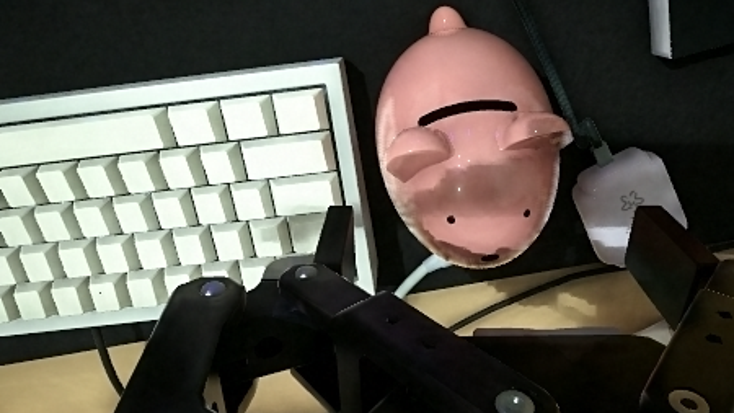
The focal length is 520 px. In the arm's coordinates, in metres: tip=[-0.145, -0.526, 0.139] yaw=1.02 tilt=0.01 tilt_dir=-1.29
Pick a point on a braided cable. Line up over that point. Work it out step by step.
Braided cable: pixel (588, 131)
Spot straight below the gripper: (458, 131)
Gap right in the image ~ 0.061 m
Gap up in the image ~ 0.004 m
Image right, in the arm's axes = (cos(yaw), sin(yaw)) = (cos(1.02), sin(1.02)) = (0.523, 0.852)
Image up, in the arm's axes = (-sin(yaw), cos(yaw)) = (-0.852, 0.523)
Move = gap right * image right + gap up * image up = 0.061 * (0.523, 0.852) + 0.004 * (-0.852, 0.523) = (0.028, 0.054) m
Goal = tip + move = (-0.145, -0.526) + (0.028, 0.054) = (-0.117, -0.472) m
Length of the move = sqrt(0.028**2 + 0.054**2) = 0.061 m
Lined up already (within 0.02 m)? 0.061 >= 0.02, so no
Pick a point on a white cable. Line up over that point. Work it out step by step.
White cable: pixel (415, 278)
Spot straight below the gripper: (458, 131)
Gap right in the image ~ -0.021 m
Gap up in the image ~ -0.084 m
Image right, in the arm's axes = (cos(yaw), sin(yaw)) = (cos(1.02), sin(1.02)) = (0.523, 0.852)
Image up, in the arm's axes = (-sin(yaw), cos(yaw)) = (-0.852, 0.523)
Move = gap right * image right + gap up * image up = -0.021 * (0.523, 0.852) + (-0.084) * (-0.852, 0.523) = (0.061, -0.062) m
Goal = tip + move = (-0.145, -0.526) + (0.061, -0.062) = (-0.084, -0.588) m
Length of the move = sqrt(0.061**2 + (-0.062)**2) = 0.087 m
Lined up already (within 0.02 m)? 0.087 >= 0.02, so no
